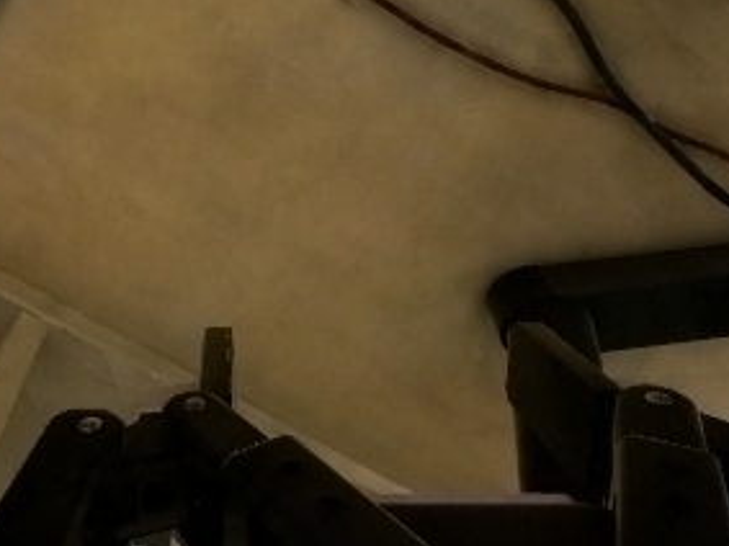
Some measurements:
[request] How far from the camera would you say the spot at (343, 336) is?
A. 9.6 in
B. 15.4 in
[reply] B
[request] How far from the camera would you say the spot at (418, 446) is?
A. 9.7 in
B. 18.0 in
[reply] B
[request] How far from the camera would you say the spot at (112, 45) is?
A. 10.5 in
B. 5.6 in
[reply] A
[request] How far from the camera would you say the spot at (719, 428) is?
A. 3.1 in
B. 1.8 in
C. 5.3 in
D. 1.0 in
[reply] C
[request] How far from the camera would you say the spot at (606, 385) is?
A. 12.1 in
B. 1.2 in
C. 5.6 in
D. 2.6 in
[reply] C
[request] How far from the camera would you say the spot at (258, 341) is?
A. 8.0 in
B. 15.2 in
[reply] B
